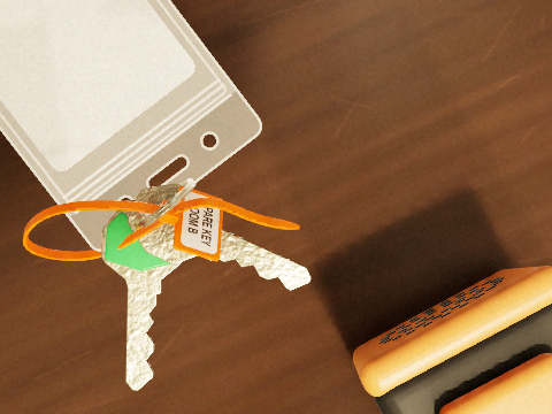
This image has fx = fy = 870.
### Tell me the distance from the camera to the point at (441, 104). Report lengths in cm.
The depth is 38.9cm.

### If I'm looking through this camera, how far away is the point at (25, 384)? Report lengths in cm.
Maybe 38.8cm.

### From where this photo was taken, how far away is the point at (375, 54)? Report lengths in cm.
Approximately 39.2cm.

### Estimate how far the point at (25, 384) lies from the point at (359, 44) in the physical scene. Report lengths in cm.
Straight line: 21.3cm.

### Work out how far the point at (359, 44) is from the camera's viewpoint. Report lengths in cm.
About 39.3cm from the camera.

